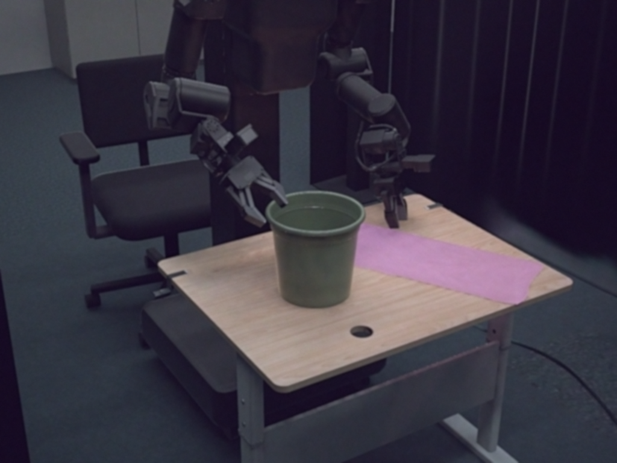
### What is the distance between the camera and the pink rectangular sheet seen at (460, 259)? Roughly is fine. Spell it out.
Two hundred eighteen centimetres.

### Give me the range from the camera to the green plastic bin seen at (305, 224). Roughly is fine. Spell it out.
Two hundred seven centimetres.

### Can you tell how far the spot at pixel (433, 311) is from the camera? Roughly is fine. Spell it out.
One hundred ninety-six centimetres.

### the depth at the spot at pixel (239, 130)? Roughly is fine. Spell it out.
Two hundred forty-one centimetres.

